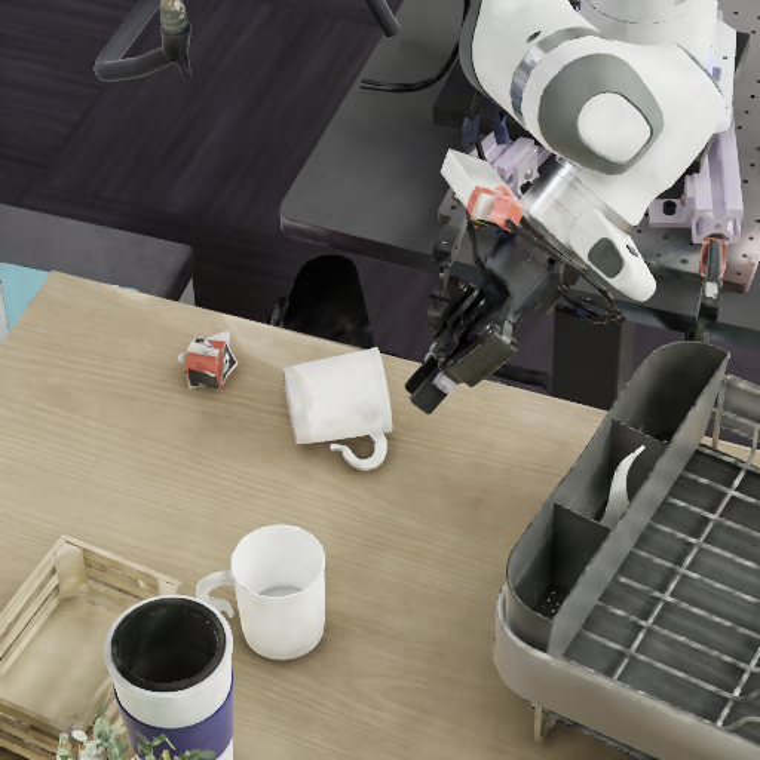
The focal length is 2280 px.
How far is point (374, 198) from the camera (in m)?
2.219
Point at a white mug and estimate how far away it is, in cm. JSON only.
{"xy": [333, 398], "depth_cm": 189.3}
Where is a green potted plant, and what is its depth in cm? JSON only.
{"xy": [104, 734], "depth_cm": 152.2}
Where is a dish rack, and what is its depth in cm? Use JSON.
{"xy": [542, 682], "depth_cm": 164.8}
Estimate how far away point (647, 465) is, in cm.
175.9
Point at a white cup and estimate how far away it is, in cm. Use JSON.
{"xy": [263, 572], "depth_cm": 180.1}
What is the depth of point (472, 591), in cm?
182.4
